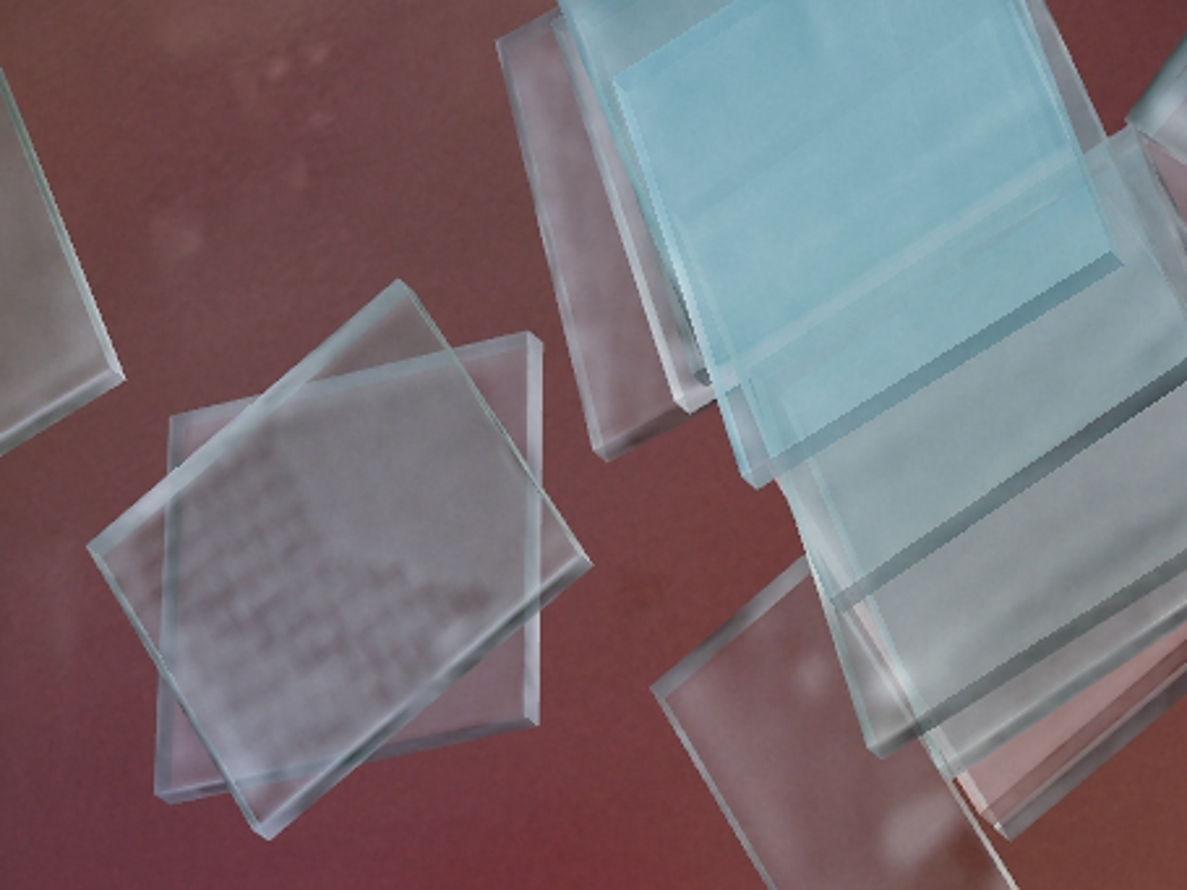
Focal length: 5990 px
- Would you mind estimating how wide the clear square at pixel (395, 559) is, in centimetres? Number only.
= 5.0
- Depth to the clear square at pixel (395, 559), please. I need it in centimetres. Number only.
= 69.9
